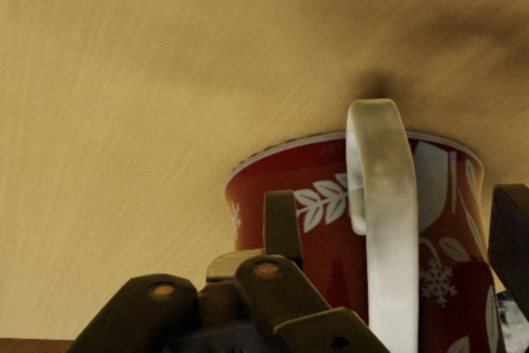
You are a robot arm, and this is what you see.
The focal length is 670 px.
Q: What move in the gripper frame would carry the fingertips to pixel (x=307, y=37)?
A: Left: 0.8 in, up: 1.8 in, forward: 0.2 in
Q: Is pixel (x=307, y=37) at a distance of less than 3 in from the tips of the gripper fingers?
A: Yes
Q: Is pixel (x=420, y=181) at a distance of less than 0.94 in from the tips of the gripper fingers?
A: No
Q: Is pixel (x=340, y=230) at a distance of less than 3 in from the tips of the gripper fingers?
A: Yes
